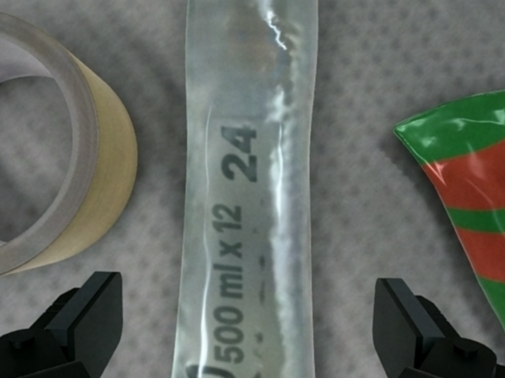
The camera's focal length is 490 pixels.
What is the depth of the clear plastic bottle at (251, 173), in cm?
16.7
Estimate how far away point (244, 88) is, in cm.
16.5
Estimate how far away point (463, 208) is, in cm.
19.4
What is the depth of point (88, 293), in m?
0.13
